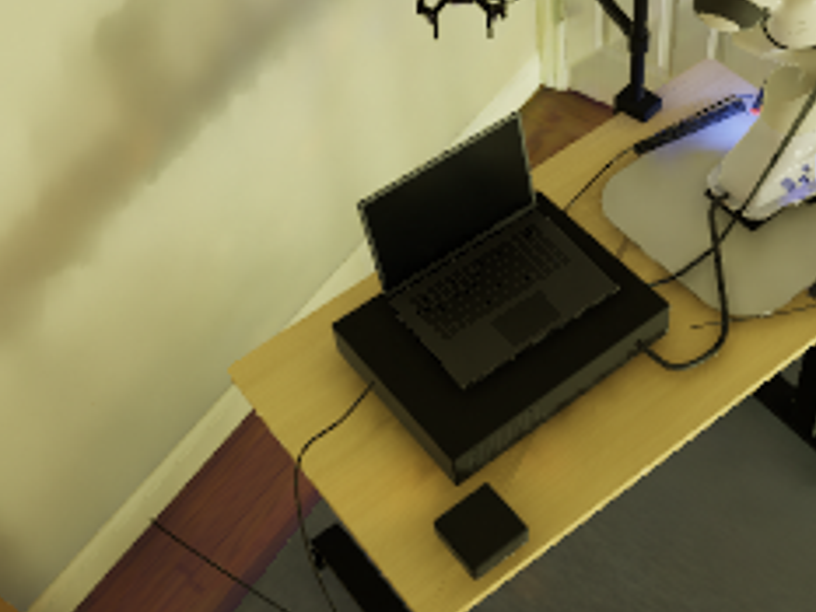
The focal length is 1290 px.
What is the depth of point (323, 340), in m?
2.37
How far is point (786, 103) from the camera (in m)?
2.29
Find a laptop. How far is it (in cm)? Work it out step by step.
Location: (492, 330)
Opposite edges: (427, 162), (534, 345)
Apparent size = sqrt((534 - 427)^2 + (345 - 162)^2) = 212 px
Real size ≈ 36.2 cm
Depth = focal length * real size / apparent size = 1290 * 36.2 / 212 = 220.3 cm
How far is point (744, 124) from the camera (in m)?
2.59
